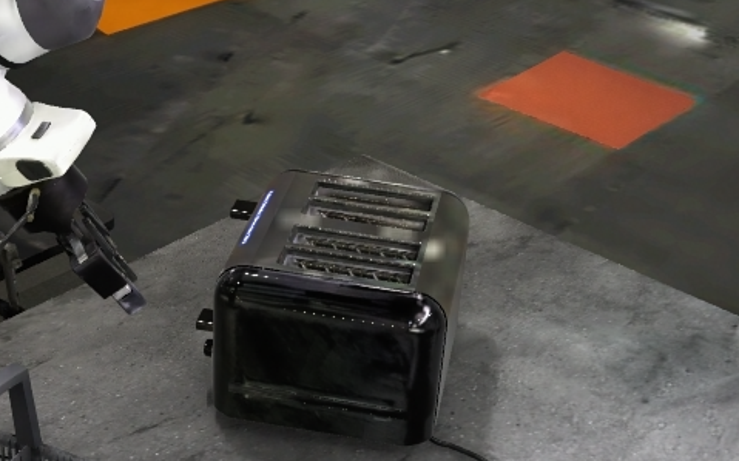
Q1. What's the range from the camera to the point at x=54, y=421? Round it.
A1. 1.4 m

Q2. Tell me the distance between the point at x=188, y=373 and the point at x=309, y=373. Round it.
A2. 0.2 m

Q3. Is the camera more than 4 m away from the point at x=645, y=366? Answer yes or no.
A3. no

